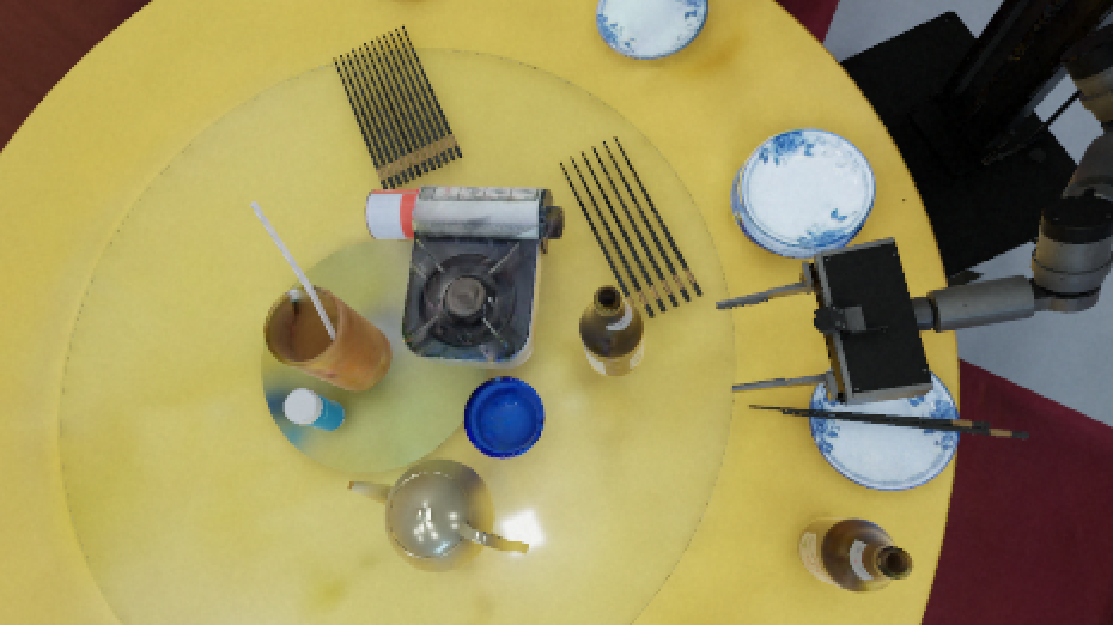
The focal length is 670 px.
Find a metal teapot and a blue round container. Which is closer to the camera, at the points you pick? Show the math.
Metal teapot: pixel (446, 504), depth ~ 75.1 cm
Blue round container: pixel (501, 401), depth ~ 87.7 cm
Comparison: 75.1 < 87.7
Closer: metal teapot
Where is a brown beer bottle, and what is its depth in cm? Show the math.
Location: (606, 336)
Opposite edges: (579, 331), (643, 331)
Apparent size = 643 - 579 = 64 px
True size ~ 7.1 cm
Depth = focal length * true size / apparent size = 670 * 7.1 / 64 = 74.3 cm
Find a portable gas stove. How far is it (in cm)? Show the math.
Location: (453, 233)
Opposite edges: (461, 366), (464, 187)
Apparent size = sqrt((464 - 461)**2 + (366 - 187)**2) = 179 px
True size ~ 23.6 cm
Depth = focal length * true size / apparent size = 670 * 23.6 / 179 = 88.3 cm
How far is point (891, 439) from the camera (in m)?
0.807
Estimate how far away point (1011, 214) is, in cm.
125.6
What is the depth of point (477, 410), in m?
0.856
